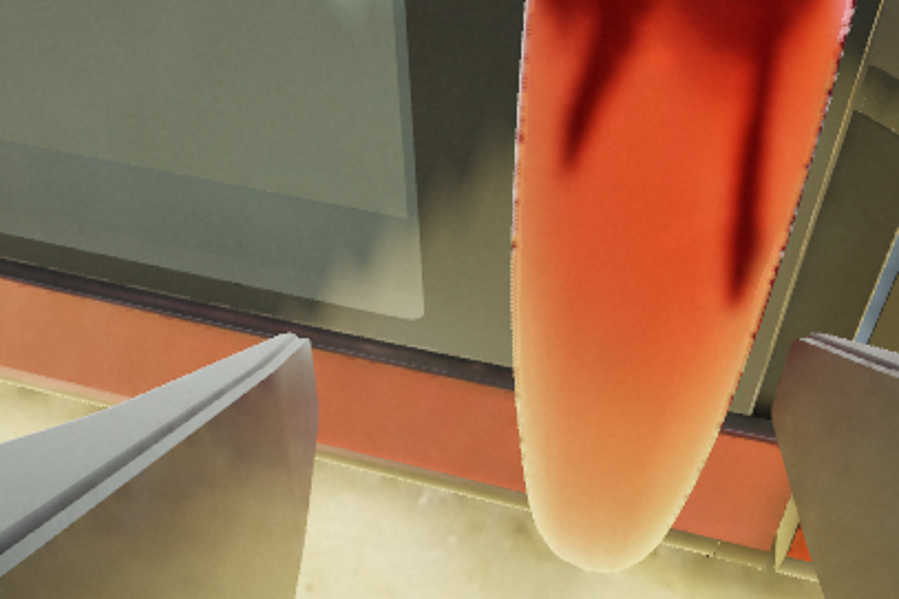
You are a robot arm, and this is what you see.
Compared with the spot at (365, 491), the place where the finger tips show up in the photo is higher.
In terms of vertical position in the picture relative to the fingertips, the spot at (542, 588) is further down.
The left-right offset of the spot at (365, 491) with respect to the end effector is 3 cm left.
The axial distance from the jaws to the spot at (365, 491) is 8 cm.
